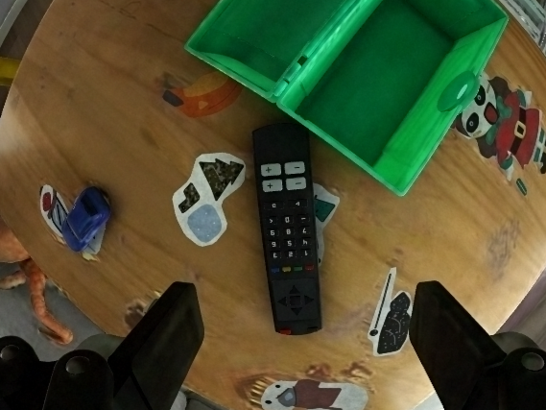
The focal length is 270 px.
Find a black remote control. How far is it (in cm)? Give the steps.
Pixel: (288, 212)
Endpoints: (261, 231), (316, 226)
Apparent size = sqrt((316 - 261)^2 + (231 - 226)^2) = 55 px
Real size ≈ 3.7 cm
Distance = focal length * real size / apparent size = 270 * 3.7 / 55 = 18.2 cm
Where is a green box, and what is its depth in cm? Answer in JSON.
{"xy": [332, 38], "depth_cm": 12.2}
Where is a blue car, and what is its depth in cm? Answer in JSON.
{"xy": [86, 214], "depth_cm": 16.5}
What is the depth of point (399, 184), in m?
0.135
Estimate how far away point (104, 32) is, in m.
0.164
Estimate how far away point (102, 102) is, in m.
0.174
